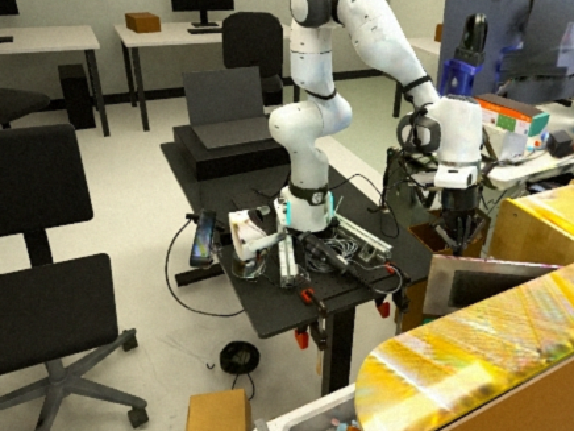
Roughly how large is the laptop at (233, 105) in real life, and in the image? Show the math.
Actual size ~ 32.9 cm
Opposite edges: (188, 113), (263, 100)
Apparent size = sqrt((263 - 188)**2 + (113 - 100)**2) = 76 px
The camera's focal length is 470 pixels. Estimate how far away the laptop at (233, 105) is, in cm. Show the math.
Distance = focal length * actual size / apparent size = 470 * 32.9 / 76 = 203.5 cm
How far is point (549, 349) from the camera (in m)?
0.776
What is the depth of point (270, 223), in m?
1.508
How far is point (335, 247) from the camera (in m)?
1.412
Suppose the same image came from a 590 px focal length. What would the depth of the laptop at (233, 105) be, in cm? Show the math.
Distance = focal length * actual size / apparent size = 590 * 32.9 / 76 = 255.4 cm
